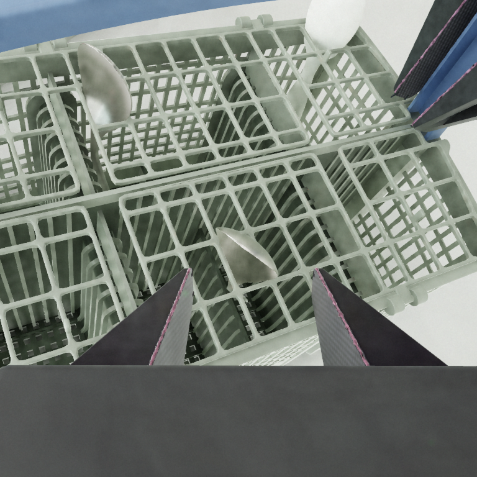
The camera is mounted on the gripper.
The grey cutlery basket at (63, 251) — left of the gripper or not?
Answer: Yep.
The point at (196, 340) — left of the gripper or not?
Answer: Yep.
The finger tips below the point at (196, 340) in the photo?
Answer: Nope.
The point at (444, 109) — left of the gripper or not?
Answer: Nope.
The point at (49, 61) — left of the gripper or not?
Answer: Yep.
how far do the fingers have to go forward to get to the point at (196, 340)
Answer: Depth-wise, along the approach, the point at (196, 340) lies in front of the fingers by 3.5 inches.
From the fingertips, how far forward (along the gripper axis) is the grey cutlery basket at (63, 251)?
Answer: Along where the gripper points, the separation between its tips and the grey cutlery basket at (63, 251) is 2.0 inches.
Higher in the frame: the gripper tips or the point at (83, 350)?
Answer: The gripper tips are higher in the frame.
